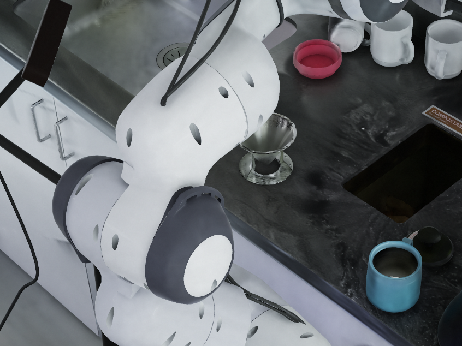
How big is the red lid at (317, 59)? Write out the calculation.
Real size ≈ 9.5 cm
Opposite edges: (292, 59), (341, 59)
Size in pixels = 341 - 292 = 49 px
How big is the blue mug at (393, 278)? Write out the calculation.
Real size ≈ 11.3 cm
Opposite edges: (391, 312), (396, 240)
Size in pixels = √((396 - 391)² + (312 - 240)²) = 72 px
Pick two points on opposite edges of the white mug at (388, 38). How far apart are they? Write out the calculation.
Real size ≈ 7.7 cm
Opposite edges: (370, 39), (411, 37)
Size in pixels = √((411 - 370)² + (39 - 37)²) = 41 px
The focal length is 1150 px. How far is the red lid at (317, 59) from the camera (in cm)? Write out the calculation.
Depth = focal length · real size / size in pixels = 1150 · 9.5 / 49 = 223.0 cm
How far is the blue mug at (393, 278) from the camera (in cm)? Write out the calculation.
Depth = focal length · real size / size in pixels = 1150 · 11.3 / 72 = 180.5 cm
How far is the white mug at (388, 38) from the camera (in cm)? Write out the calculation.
Depth = focal length · real size / size in pixels = 1150 · 7.7 / 41 = 216.0 cm
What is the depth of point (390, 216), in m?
2.204
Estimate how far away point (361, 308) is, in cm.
183.2
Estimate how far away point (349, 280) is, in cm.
187.0
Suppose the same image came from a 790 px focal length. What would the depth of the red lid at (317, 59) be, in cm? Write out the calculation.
Depth = focal length · real size / size in pixels = 790 · 9.5 / 49 = 153.2 cm
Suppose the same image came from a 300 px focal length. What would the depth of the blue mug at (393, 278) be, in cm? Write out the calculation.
Depth = focal length · real size / size in pixels = 300 · 11.3 / 72 = 47.1 cm
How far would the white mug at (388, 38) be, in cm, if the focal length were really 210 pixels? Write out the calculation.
Depth = focal length · real size / size in pixels = 210 · 7.7 / 41 = 39.4 cm
